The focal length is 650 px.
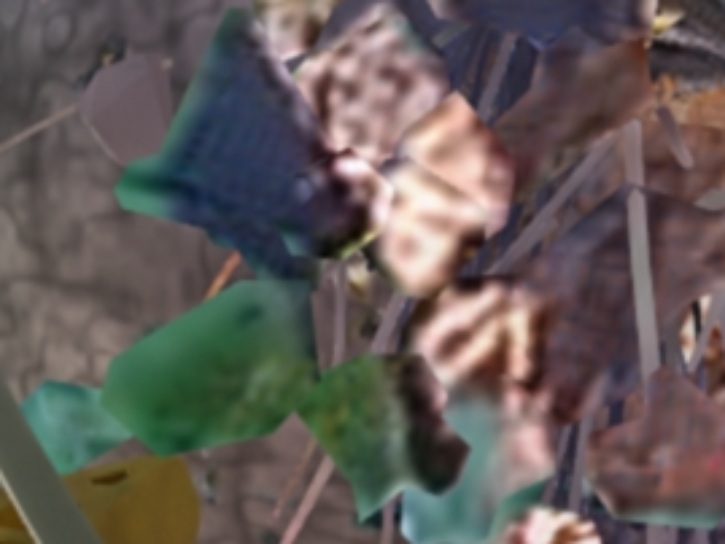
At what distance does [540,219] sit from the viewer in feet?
0.340

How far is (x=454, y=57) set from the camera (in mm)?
108

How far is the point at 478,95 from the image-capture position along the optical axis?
109mm

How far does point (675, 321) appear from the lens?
0.091 metres

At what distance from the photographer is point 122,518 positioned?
8.1 centimetres
